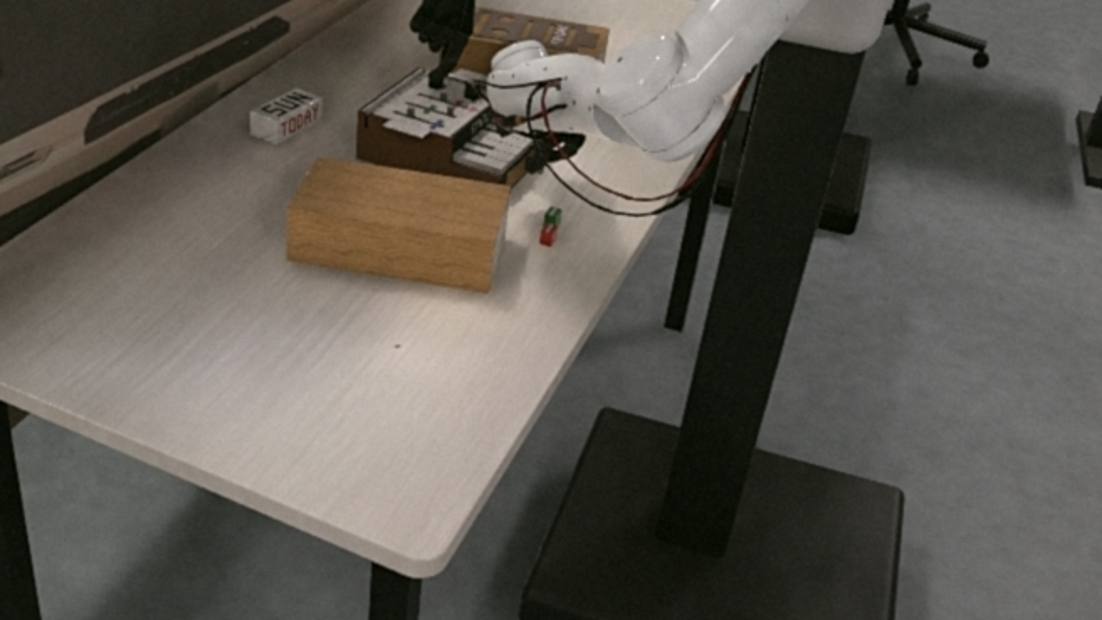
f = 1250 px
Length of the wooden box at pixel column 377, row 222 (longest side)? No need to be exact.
0.3 m

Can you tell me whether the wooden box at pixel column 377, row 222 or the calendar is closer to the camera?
the wooden box

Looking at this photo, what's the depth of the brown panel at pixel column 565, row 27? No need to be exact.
2.2 m

